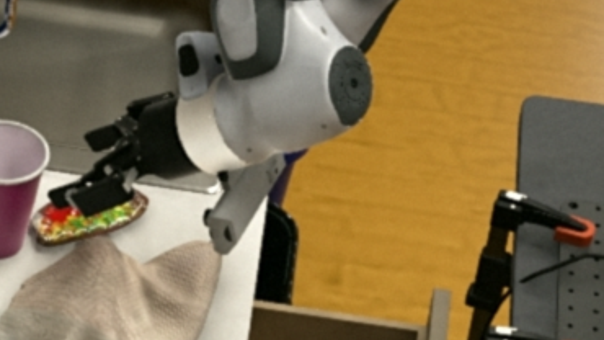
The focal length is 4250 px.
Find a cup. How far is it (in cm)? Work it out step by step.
Pixel: (15, 164)
Edge pixels: (3, 121), (3, 259)
Size in pixels = 259 − 121 = 138 px
True size ≈ 13.5 cm
Depth = focal length × true size / size in pixels = 4250 × 13.5 / 138 = 415.8 cm
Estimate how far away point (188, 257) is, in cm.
410.4
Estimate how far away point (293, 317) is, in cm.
422.3
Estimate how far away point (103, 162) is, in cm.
398.0
